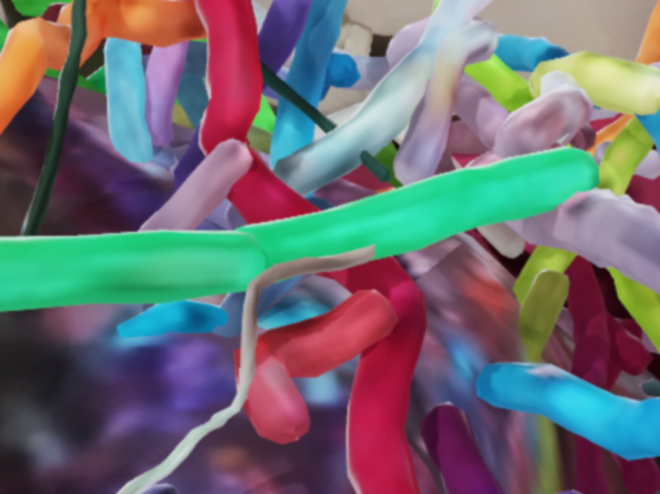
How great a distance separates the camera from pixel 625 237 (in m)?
0.142

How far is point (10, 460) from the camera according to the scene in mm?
147

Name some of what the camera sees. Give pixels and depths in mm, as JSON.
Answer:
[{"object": "bent green strand", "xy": [189, 262], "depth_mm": 136}]

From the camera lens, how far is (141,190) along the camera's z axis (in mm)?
184

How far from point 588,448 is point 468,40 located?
5.1 cm

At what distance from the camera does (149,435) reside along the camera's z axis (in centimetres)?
14.8

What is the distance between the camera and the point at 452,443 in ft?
0.478

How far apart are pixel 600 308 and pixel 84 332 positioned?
0.079m

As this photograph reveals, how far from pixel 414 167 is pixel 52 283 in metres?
0.062

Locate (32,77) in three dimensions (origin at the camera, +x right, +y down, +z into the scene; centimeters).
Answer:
(-3.1, -1.8, 16.3)

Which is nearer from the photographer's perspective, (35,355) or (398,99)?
(35,355)

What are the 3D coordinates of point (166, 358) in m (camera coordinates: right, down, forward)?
(-0.016, 0.011, 0.158)

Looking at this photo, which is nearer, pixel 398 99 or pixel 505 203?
pixel 505 203

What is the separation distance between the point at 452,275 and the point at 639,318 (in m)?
0.027

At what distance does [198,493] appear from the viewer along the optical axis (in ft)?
0.470

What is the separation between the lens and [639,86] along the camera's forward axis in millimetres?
179

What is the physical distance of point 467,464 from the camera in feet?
0.471
